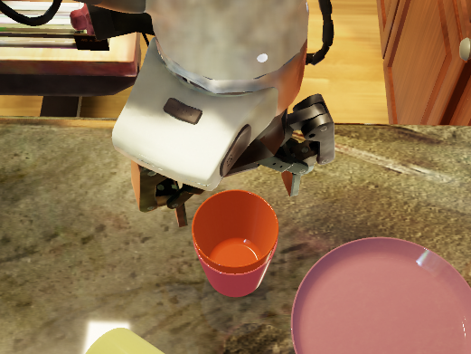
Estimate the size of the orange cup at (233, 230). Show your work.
Actual size ≈ 7.7 cm
Endpoints: (193, 217), (274, 244)
Size in pixels = √((274 − 193)² + (244 − 217)²) = 85 px
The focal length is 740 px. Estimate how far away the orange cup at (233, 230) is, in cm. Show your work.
Depth = focal length × actual size ÷ size in pixels = 740 × 7.7 ÷ 85 = 67.0 cm
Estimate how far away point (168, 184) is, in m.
0.55
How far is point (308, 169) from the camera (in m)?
0.58
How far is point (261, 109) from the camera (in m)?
0.41
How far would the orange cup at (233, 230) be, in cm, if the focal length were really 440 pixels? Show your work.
Depth = focal length × actual size ÷ size in pixels = 440 × 7.7 ÷ 85 = 39.9 cm
